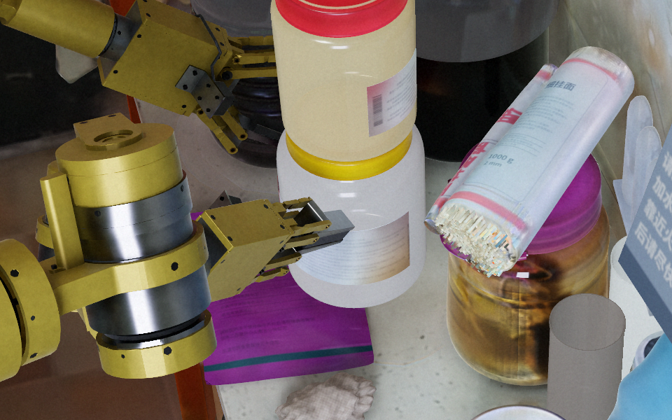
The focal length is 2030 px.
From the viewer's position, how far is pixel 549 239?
70.71 inches

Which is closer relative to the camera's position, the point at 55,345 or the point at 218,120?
the point at 55,345

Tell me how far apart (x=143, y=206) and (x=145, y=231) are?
1.6 cm

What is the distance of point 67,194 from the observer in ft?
3.987

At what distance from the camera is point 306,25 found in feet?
5.689

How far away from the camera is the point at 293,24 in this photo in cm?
174.3

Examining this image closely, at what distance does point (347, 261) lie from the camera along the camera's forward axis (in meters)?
1.901

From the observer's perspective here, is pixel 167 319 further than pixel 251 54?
No

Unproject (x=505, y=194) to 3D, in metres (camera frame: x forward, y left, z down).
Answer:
(1.743, -0.145, -0.014)

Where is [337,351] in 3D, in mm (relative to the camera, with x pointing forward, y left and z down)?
(1972, -2, 137)

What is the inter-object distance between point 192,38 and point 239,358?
0.327 meters

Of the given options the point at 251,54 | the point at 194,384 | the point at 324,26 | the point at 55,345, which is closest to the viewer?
the point at 55,345

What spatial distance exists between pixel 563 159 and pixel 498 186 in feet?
0.233

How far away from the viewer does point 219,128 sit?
192.6 cm

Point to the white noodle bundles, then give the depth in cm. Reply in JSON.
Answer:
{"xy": [482, 204], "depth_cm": 173.4}

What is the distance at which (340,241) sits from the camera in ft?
6.084

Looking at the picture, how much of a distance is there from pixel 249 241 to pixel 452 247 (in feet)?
0.660

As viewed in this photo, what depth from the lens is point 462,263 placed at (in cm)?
185.2
